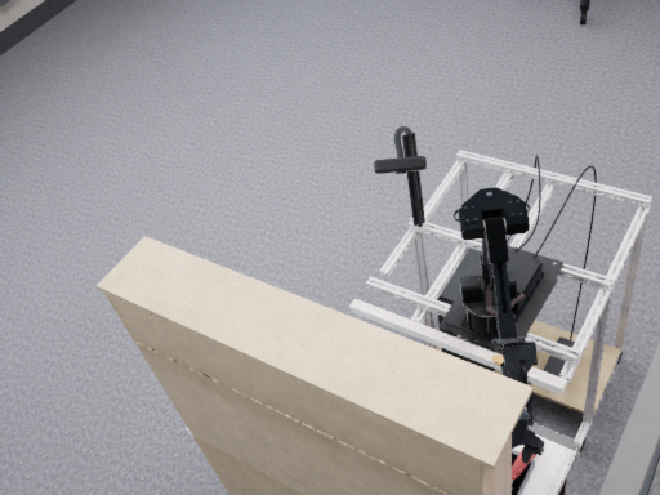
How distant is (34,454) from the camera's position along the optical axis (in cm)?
221.3

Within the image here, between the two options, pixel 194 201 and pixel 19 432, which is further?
pixel 194 201

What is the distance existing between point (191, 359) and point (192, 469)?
108.6 cm

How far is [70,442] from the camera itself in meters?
2.219

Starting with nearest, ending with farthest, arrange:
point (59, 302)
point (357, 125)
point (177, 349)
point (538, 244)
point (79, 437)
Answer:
point (177, 349) < point (79, 437) < point (538, 244) < point (59, 302) < point (357, 125)

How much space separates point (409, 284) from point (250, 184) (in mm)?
827

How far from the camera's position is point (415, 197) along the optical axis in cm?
161.7

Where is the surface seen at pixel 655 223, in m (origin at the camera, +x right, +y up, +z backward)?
(1.057, 0.077, -2.402)

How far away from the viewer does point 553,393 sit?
1.954 metres

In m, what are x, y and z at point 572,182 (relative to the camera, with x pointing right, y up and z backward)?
(0.556, 0.149, -1.693)

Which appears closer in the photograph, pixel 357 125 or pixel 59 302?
pixel 59 302

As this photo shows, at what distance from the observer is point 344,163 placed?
2879 millimetres

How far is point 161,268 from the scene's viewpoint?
44.06 inches

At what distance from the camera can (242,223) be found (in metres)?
2.744

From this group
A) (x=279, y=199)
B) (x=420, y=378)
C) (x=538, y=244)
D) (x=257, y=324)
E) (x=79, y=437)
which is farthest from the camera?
(x=279, y=199)

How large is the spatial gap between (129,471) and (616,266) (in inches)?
56.61

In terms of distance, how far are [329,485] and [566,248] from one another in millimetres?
1489

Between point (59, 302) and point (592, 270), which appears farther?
point (59, 302)

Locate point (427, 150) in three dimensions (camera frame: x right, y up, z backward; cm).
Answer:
(37.5, 37.5, -284.5)

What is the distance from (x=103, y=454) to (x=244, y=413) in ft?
3.935

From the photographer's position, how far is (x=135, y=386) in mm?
2320

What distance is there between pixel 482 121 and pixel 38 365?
1.855 m

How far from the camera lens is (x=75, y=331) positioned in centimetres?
252.1
